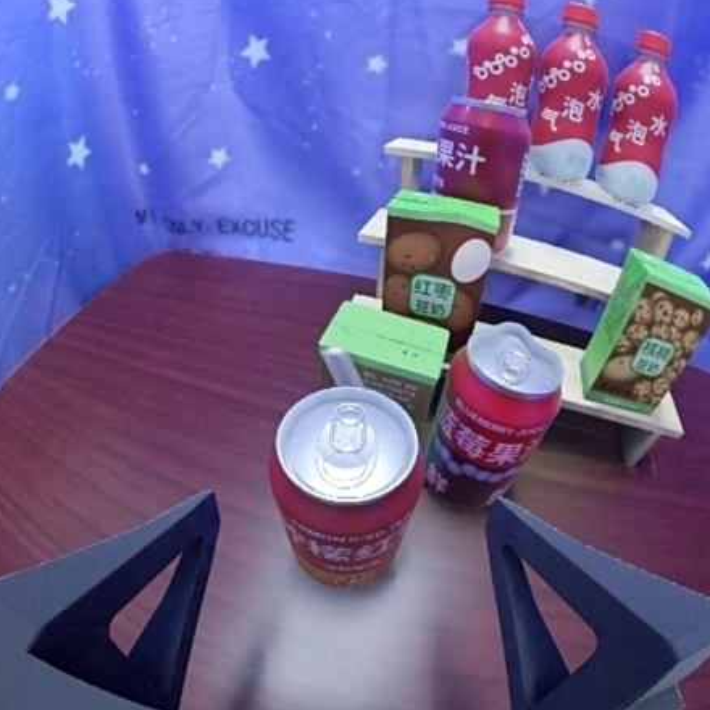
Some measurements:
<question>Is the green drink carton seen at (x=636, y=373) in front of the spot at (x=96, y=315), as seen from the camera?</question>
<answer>yes</answer>
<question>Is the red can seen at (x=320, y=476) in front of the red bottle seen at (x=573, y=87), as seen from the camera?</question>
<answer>yes</answer>
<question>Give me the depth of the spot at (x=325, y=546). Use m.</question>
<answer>about 0.136m</answer>
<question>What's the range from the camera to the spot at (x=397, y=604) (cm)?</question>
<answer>about 18.3cm</answer>
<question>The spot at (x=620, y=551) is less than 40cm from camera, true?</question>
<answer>yes</answer>
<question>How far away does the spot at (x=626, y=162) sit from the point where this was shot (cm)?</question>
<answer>about 22.0cm</answer>
